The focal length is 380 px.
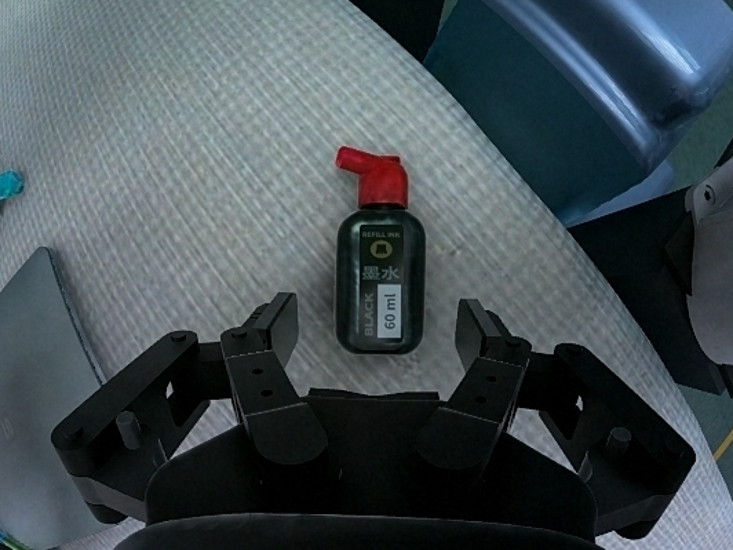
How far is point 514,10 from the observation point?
0.271 metres

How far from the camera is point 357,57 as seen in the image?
0.225 meters

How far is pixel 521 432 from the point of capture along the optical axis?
21.3 centimetres

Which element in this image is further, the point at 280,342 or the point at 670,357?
the point at 670,357

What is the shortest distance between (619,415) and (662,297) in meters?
0.231

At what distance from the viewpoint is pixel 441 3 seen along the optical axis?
1.312 feet

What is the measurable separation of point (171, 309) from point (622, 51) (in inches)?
15.85

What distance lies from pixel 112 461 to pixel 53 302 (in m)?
0.232

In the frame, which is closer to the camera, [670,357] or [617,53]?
[617,53]

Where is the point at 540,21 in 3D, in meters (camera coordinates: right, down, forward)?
(0.159, -0.235, 0.267)

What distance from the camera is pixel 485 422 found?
6.2 centimetres

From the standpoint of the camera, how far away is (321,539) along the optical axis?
23mm

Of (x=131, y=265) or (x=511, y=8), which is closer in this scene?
(x=131, y=265)

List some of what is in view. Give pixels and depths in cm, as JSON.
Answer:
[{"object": "small black bottle", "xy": [363, 323], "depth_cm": 19.1}]

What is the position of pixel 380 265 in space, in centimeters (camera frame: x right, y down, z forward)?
(0.7, -0.5, 19.1)

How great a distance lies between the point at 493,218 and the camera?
218mm

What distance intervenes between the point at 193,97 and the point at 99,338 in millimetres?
184

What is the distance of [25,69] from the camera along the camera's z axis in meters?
0.239
